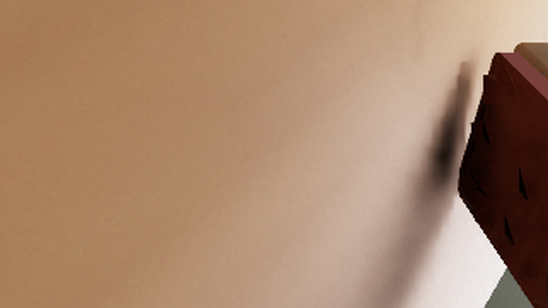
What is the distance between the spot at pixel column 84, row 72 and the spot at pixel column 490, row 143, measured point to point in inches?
2.3 inches
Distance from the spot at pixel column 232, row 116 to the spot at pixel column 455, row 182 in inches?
2.2 inches
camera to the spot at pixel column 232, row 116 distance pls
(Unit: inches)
1.5 inches
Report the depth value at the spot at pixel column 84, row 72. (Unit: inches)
1.0 inches
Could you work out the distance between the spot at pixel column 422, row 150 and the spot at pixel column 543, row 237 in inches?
0.5 inches
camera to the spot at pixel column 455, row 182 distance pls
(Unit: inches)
3.5 inches
